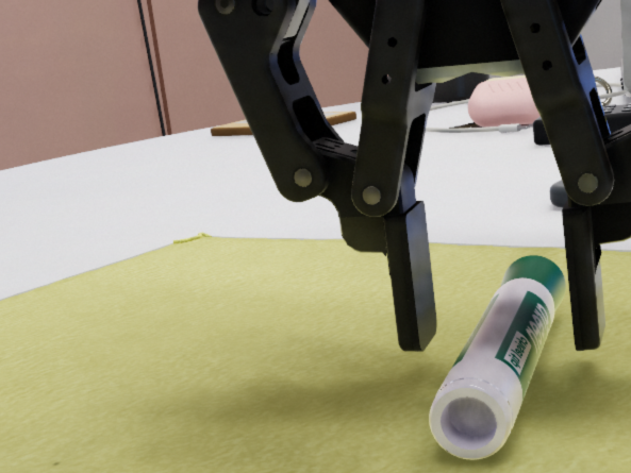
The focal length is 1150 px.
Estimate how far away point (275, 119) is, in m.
0.296
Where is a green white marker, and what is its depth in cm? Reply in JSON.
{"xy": [512, 320], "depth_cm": 29.3}
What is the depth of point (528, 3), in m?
0.266
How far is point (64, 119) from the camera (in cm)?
186.6
